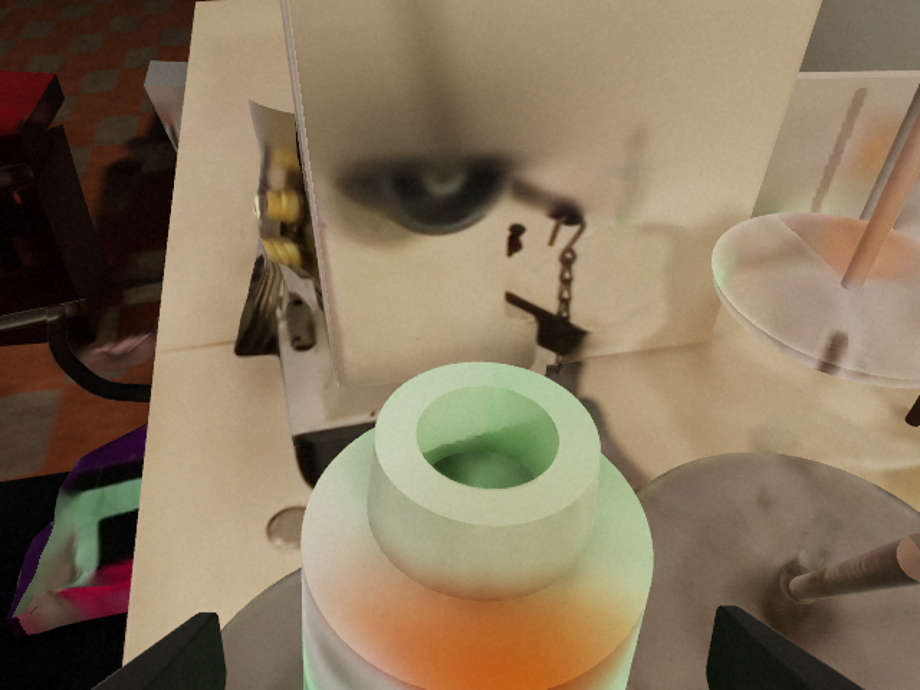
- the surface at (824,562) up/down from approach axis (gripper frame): 51 millimeters down
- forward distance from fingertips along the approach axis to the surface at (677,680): 54 millimeters
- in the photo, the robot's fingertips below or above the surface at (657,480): below
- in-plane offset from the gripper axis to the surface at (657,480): 63 millimeters right / 40 millimeters down
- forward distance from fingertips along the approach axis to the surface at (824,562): 83 millimeters
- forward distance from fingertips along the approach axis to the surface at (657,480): 109 millimeters
